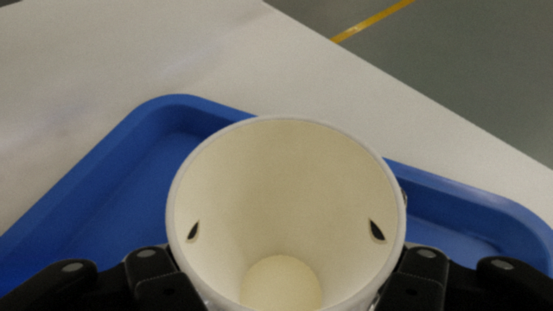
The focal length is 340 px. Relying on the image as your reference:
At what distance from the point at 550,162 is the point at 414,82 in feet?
2.017

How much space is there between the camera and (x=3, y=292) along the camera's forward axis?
0.793 feet

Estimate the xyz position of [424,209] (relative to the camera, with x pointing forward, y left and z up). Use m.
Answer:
(0.287, -0.125, -0.046)

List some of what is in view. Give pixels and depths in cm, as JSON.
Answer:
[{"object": "white paper cup", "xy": [275, 228], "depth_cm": 18.9}]

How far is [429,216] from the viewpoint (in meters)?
0.289

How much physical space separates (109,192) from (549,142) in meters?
1.612

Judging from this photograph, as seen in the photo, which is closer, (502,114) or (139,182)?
(139,182)

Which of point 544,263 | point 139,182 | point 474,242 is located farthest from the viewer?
point 139,182

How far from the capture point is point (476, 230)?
0.277 metres

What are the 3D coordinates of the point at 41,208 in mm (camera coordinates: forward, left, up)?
(264, 182, -41)

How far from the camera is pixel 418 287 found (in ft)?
0.247

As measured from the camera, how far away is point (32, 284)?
0.085 m

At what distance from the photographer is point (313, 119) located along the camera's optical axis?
0.136m

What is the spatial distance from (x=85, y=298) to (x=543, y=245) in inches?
11.41

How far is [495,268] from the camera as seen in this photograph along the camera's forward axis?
91 mm

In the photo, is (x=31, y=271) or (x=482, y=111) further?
(x=482, y=111)

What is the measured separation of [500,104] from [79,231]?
1.686 m

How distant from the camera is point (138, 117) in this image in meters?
0.326
